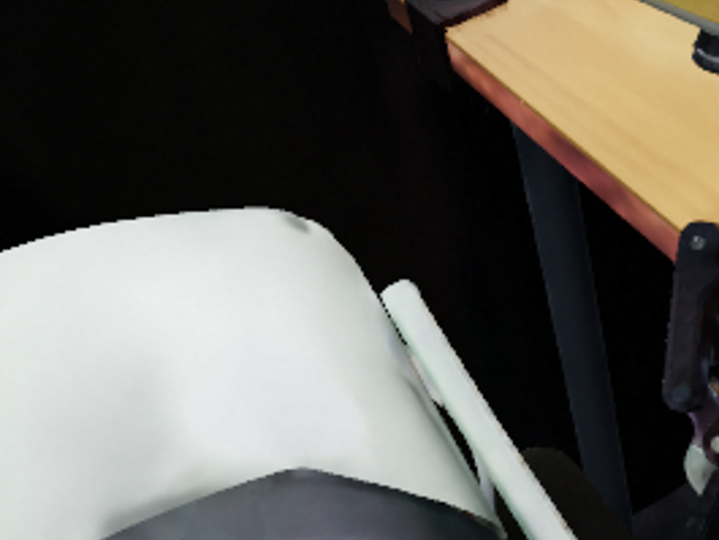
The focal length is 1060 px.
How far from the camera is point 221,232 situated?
219 millimetres

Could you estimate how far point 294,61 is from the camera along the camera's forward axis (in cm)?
76.2

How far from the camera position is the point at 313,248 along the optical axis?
0.23 metres

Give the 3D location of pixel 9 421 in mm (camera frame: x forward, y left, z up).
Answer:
(198, 61, -26)

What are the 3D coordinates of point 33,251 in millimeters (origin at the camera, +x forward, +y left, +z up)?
(215, 62, 4)

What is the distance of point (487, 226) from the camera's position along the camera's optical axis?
940 millimetres

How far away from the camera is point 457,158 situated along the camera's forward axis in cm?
87.9

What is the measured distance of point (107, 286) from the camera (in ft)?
0.69

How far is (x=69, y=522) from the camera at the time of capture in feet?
0.62

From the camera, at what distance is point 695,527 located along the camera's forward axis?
314mm

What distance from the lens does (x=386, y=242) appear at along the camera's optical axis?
896 millimetres

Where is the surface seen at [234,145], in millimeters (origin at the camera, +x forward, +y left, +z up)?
(771, 87, 90)
